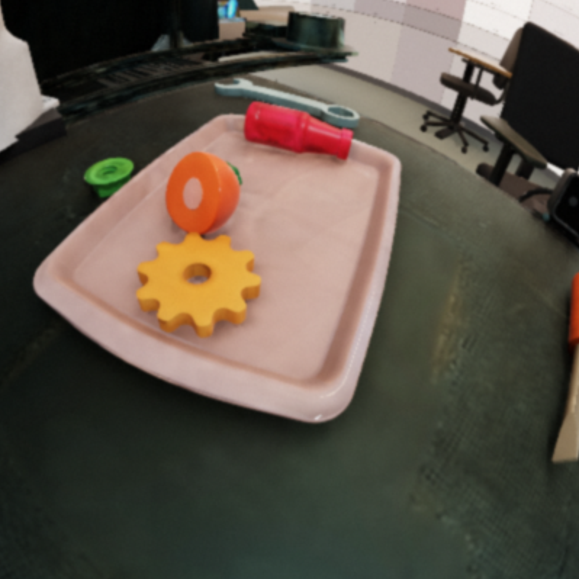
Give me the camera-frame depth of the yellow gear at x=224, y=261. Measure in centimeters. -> 14.6
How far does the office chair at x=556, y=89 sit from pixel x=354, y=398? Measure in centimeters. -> 133.6
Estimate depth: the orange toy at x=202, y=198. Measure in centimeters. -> 14.9
